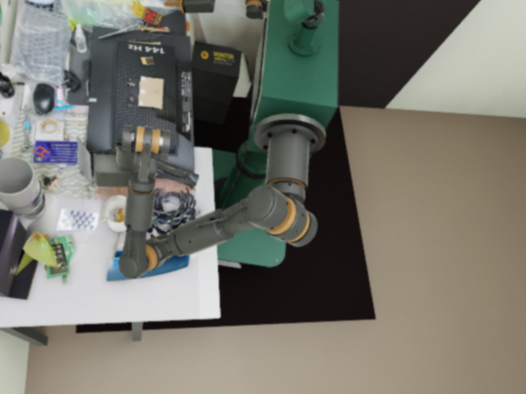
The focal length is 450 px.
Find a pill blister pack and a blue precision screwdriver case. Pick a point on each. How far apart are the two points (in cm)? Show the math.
Pill blister pack: pixel (82, 222), depth ≈ 127.9 cm
Blue precision screwdriver case: pixel (46, 144), depth ≈ 134.2 cm
Difference in the image plane ≈ 26.4 cm
Depth difference = 134.2 - 127.9 = 6.3 cm
Straight-line distance = √(difference in the image plane² + depth difference²) = √(26.4² + 6.3²) = 27.1 cm
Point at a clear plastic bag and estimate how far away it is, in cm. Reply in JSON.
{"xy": [50, 40], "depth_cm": 141.0}
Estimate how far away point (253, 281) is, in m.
2.089
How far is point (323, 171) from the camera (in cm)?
239.5
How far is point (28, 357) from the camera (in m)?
1.786
